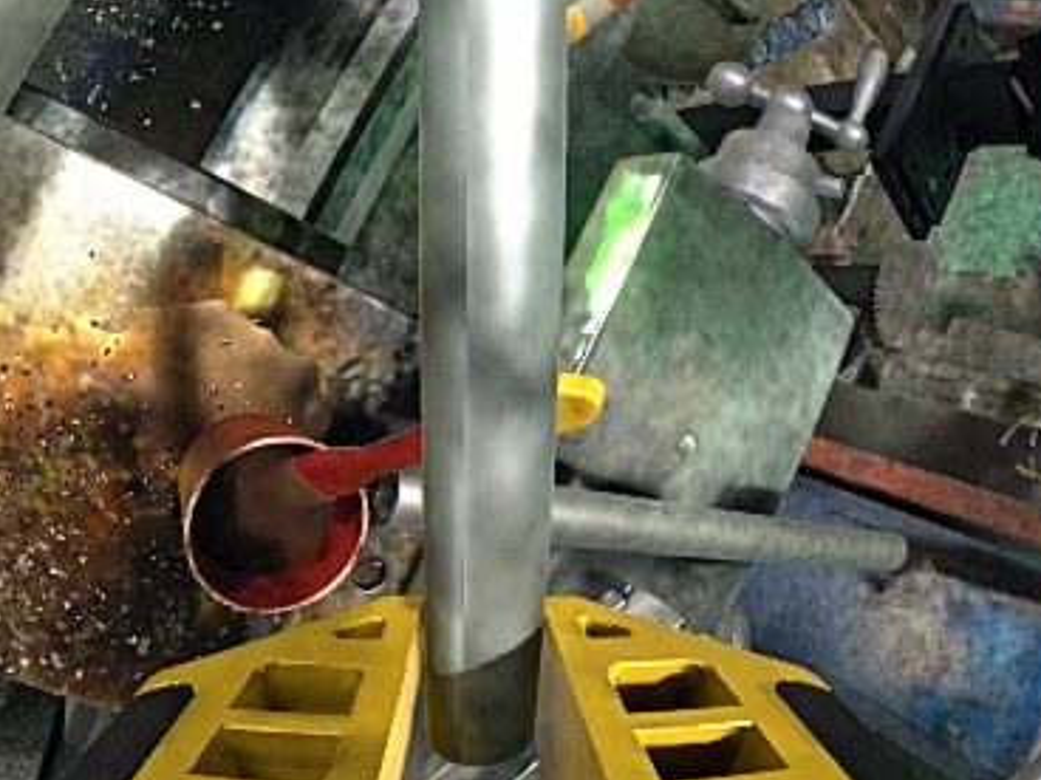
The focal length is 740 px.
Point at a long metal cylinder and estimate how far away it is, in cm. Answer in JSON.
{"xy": [473, 38], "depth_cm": 5.8}
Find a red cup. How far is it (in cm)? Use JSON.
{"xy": [247, 569], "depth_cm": 25.7}
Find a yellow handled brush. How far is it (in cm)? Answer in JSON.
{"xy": [592, 1], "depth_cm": 33.8}
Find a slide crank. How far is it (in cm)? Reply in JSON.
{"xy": [765, 185], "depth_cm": 27.7}
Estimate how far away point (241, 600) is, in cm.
23.5
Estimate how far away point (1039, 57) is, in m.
0.31
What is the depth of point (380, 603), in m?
0.09
